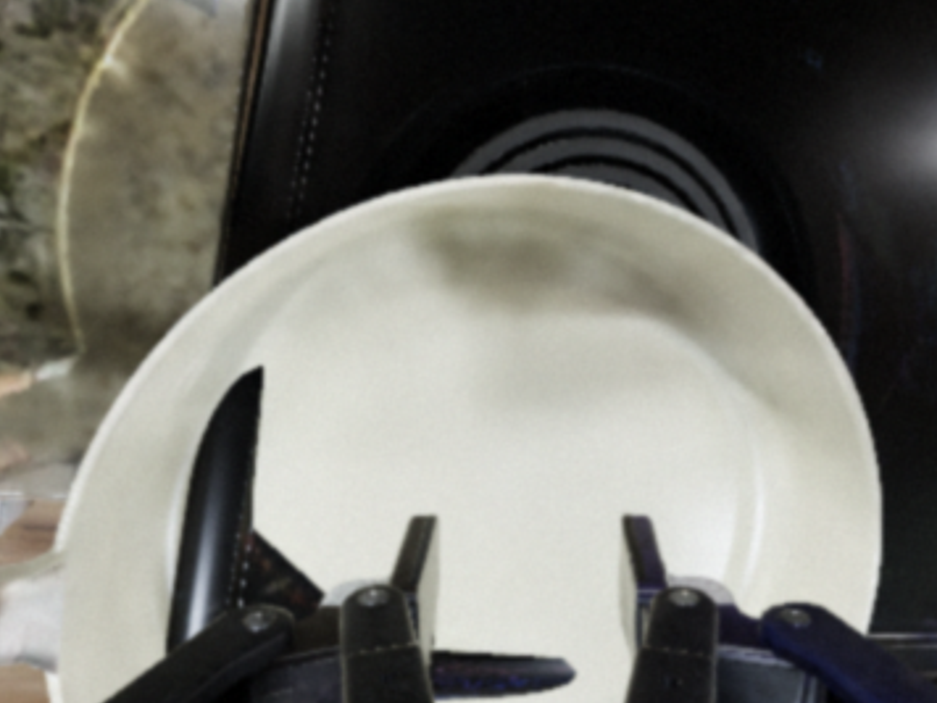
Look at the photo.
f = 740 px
Checking alignment with point (614,61): does the arm go left or right? -> right
Checking alignment with point (914,288): does the arm go left or right? -> right
After going 2.9 in forward, am I still short of point (614,61)? -> Yep.
